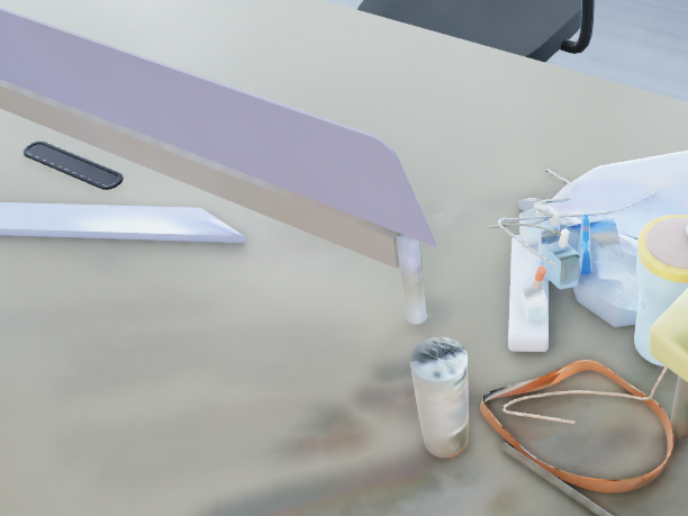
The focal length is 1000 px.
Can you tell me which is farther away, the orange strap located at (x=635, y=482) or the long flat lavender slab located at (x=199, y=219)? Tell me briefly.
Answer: The long flat lavender slab is the more distant one.
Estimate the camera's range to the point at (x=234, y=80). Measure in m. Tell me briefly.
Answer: 1.76 m or so.
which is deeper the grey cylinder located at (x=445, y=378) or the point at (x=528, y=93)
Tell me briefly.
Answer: The point at (x=528, y=93) is deeper.
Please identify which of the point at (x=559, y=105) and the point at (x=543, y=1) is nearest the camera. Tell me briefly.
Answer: The point at (x=559, y=105) sits closer.
